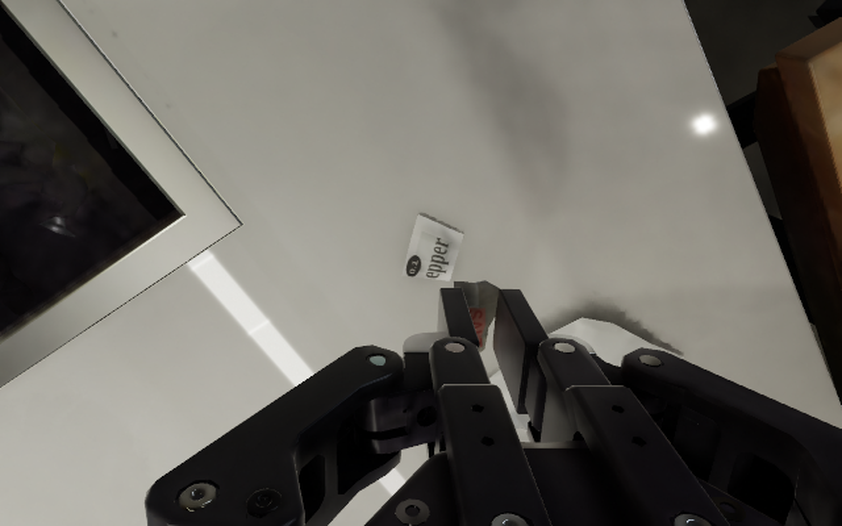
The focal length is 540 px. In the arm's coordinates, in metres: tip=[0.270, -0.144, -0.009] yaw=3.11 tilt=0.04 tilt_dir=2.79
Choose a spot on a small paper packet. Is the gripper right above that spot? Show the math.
Small paper packet: at (429, 246)
Going straight down, the gripper lands at: (445, 245)
Offset right in the image ≈ -0.008 m
Offset up in the image ≈ -0.001 m
Image right, in the arm's axes = (cos(yaw), sin(yaw)) = (cos(3.11), sin(3.11)) = (-1.000, 0.032)
Image up, in the arm's axes = (-sin(yaw), cos(yaw)) = (-0.032, -1.000)
Move = offset right × image right + offset up × image up = -0.008 × (-1.000, 0.032) + (-0.001) × (-0.032, -1.000) = (0.008, 0.001) m
Target = tip + move = (0.270, -0.144) + (0.008, 0.001) = (0.278, -0.143) m
Length of the move = √(0.008² + 0.001²) = 0.008 m
Lined up (within 0.02 m)? 0.008 < 0.02, so yes
